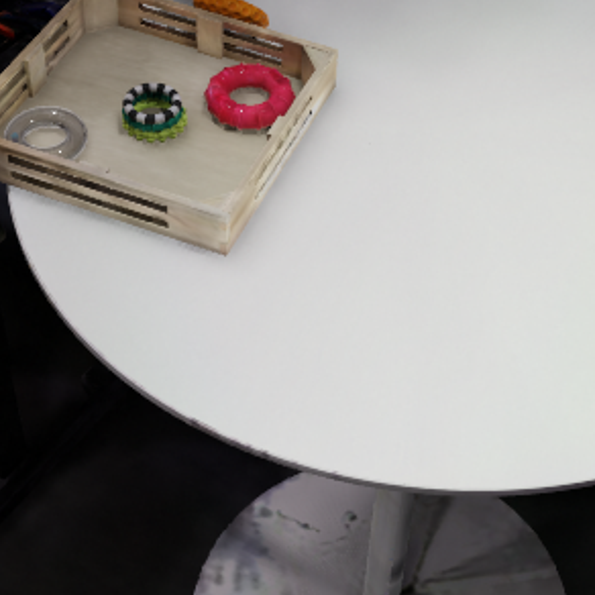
- distance from camera to the red ring near x=265, y=115 (meters): 1.50
- range to the slotted wooden tray near x=174, y=174 (meters): 1.47
- sensor-to-surface at x=496, y=333 distance (meters): 1.34
